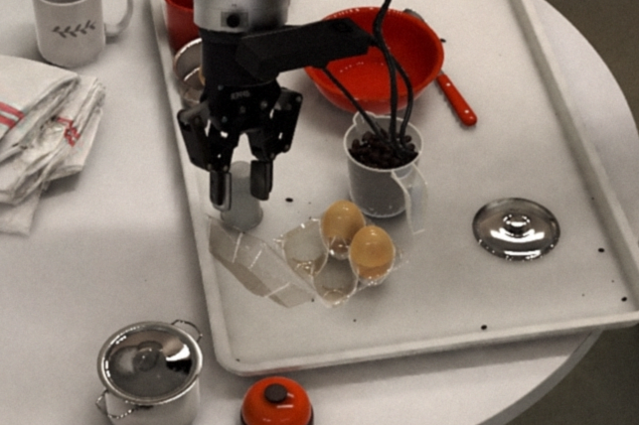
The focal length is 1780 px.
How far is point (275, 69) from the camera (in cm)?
156.4
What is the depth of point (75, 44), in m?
2.08
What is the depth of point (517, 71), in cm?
206.2
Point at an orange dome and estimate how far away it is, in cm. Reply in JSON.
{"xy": [281, 410], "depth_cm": 167.3}
